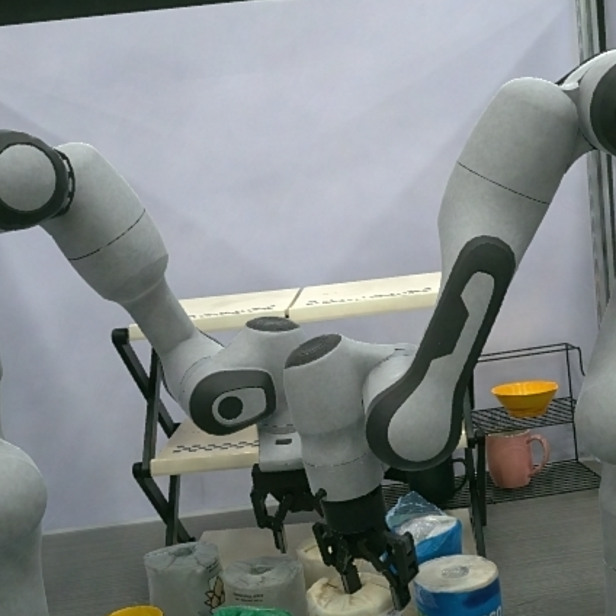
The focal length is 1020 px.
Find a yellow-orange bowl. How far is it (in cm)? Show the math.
Position in the image: (516, 403)
Edges: (499, 402), (553, 396)
Size in pixels = √((553 - 499)² + (402 - 396)²) = 54 px
True size ≈ 9.6 cm
Depth = focal length × true size / size in pixels = 1020 × 9.6 / 54 = 181.3 cm
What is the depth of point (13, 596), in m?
1.092
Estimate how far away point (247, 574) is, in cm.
135.8
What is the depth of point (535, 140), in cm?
102.3
